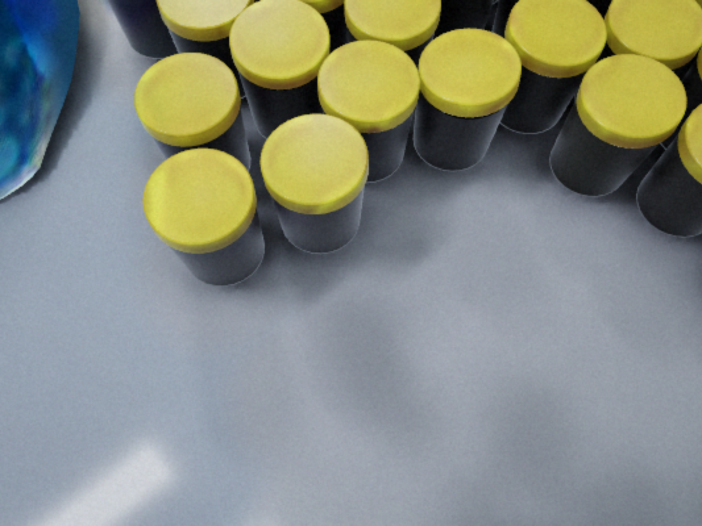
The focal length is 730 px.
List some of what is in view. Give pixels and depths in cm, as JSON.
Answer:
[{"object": "capped tube", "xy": [455, 128], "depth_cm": 23.7}]

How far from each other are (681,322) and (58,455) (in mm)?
209

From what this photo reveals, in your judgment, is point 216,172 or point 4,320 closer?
point 216,172

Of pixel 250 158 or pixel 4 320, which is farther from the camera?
pixel 250 158

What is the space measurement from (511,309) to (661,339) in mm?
51

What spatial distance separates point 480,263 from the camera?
258 mm

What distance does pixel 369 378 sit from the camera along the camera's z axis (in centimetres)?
24.1

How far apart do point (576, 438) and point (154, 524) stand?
0.13 meters

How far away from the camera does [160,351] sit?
0.24m

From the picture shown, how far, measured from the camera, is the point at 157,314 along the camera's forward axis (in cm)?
25.0

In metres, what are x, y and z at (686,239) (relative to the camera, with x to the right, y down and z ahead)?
(0.120, -0.008, 0.262)

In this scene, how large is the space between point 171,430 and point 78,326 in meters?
0.05

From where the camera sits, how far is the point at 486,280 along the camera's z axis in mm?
256

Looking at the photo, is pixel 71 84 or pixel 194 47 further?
pixel 71 84

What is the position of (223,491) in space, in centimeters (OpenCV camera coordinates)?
(-3.9, 7.0, 22.6)

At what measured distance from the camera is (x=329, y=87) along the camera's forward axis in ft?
0.74

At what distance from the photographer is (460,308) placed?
0.25m

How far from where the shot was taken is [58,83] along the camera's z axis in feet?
0.91
